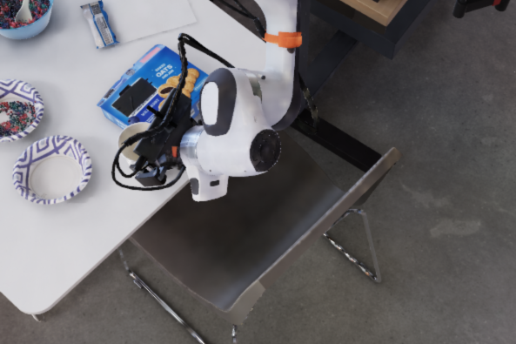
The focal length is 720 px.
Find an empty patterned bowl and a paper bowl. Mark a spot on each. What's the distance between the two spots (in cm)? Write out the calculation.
Empty patterned bowl: pixel (61, 175), depth ~ 145.7 cm
Paper bowl: pixel (26, 93), depth ~ 150.6 cm
Difference across the image ~ 19.6 cm
Depth difference = 150.6 - 145.7 = 4.9 cm
Distance = sqrt(difference across the image**2 + depth difference**2) = sqrt(19.6**2 + 4.9**2) = 20.2 cm
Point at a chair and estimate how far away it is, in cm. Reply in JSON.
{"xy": [226, 231], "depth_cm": 178.2}
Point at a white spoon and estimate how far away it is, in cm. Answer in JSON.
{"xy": [20, 15], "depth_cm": 156.2}
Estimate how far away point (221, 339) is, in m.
2.120
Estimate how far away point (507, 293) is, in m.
2.248
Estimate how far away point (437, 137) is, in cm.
245.1
